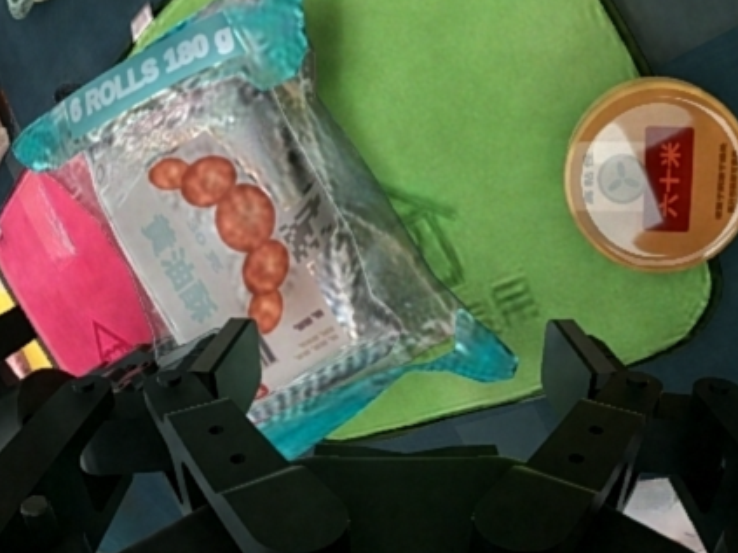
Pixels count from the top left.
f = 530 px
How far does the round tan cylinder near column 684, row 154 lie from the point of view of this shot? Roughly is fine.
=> 0.17 meters.
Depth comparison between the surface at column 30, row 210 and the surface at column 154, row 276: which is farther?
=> The surface at column 30, row 210 is more distant.
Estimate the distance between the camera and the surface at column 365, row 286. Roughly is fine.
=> Maybe 0.24 meters.
